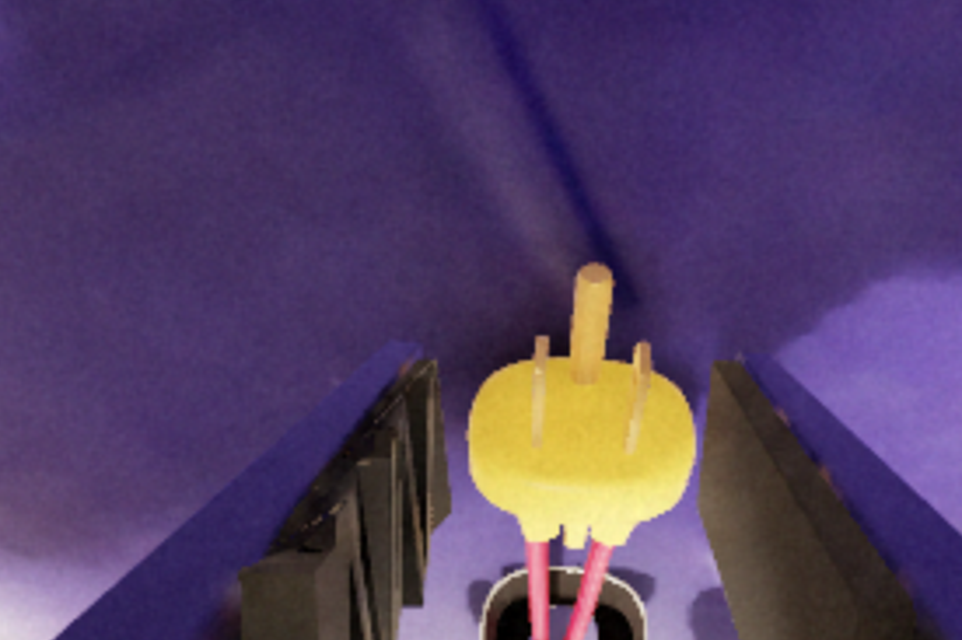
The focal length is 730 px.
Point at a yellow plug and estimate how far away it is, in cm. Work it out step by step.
Location: (550, 452)
Opposite edges: (523, 360), (669, 506)
Size in the image = sqrt((669 - 523)**2 + (506 - 360)**2) = 206 px
Actual size ~ 3.0 cm
Depth = focal length * actual size / size in the image = 730 * 3.0 / 206 = 10.6 cm
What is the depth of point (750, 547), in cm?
6.3
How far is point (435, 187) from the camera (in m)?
0.09
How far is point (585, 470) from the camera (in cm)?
9.8
